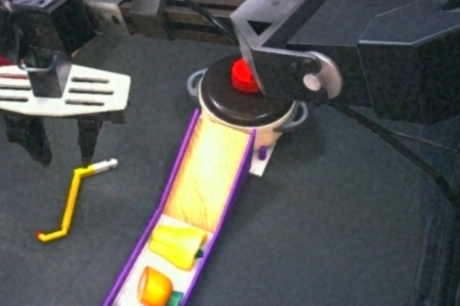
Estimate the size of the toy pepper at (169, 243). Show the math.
Physical span ≈ 5.8 cm
Opposite edges: (151, 239), (203, 252)
Apparent span = √((203 - 151)² + (252 - 239)²) = 54 px
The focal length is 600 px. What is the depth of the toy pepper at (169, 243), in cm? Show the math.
Distance = focal length × physical span / apparent span = 600 × 5.8 / 54 = 64.4 cm
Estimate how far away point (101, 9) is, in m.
0.40
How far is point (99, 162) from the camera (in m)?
0.72
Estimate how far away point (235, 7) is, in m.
0.34
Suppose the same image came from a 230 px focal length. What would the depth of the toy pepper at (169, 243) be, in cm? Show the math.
Distance = focal length × physical span / apparent span = 230 × 5.8 / 54 = 24.7 cm
